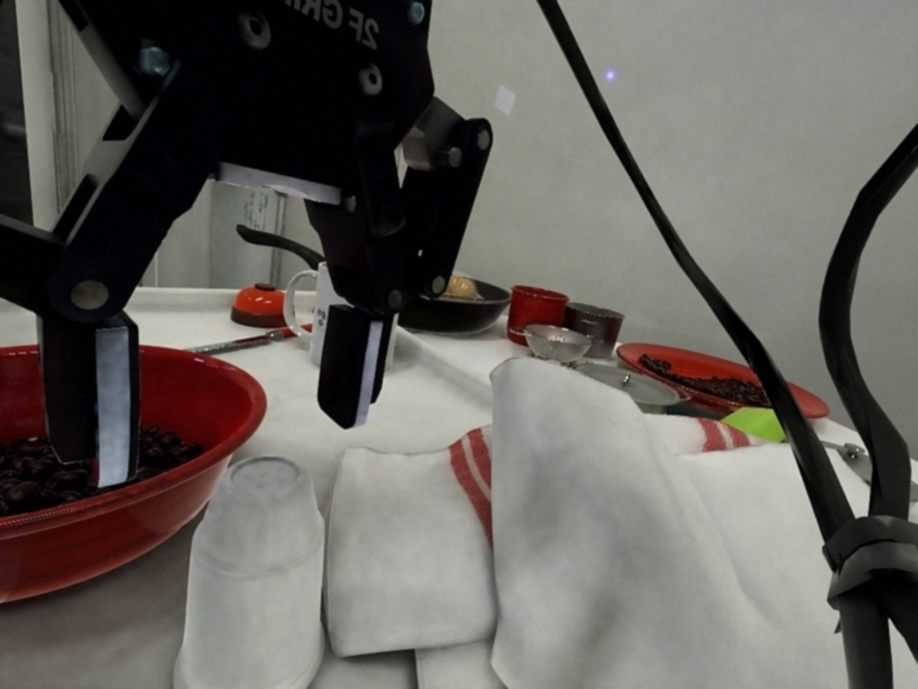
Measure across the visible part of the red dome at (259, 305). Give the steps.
Actual span ≈ 5.5 cm
Edges: (259, 283), (259, 328)
Span in pixels = 328 - 283 = 45 px
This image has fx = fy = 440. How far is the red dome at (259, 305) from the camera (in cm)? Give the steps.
Distance from the camera = focal length * actual span / span in pixels = 440 * 5.5 / 45 = 53.8 cm
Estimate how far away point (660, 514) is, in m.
0.146
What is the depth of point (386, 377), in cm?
42.5
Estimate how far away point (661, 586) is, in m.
0.132
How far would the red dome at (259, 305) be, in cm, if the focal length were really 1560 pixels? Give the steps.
Distance from the camera = focal length * actual span / span in pixels = 1560 * 5.5 / 45 = 190.7 cm
